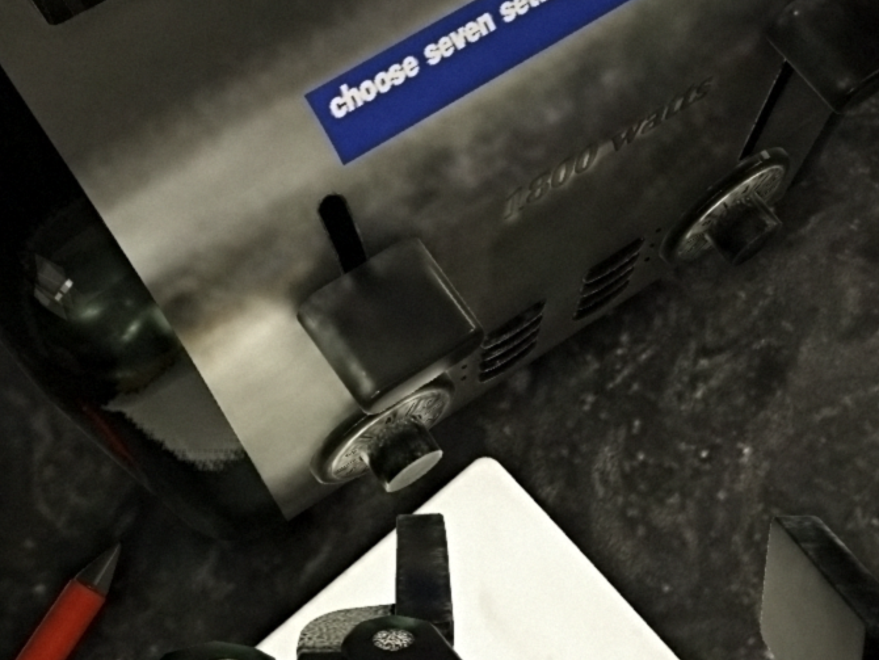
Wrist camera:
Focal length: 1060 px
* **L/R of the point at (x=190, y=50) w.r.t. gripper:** left
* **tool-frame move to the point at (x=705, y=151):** 2.1 in to the right, 2.2 in up, 6.3 in forward
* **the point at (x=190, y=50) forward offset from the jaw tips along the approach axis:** 2.9 in
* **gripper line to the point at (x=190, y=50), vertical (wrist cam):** 3.2 in up
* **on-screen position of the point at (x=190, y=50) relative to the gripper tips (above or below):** above
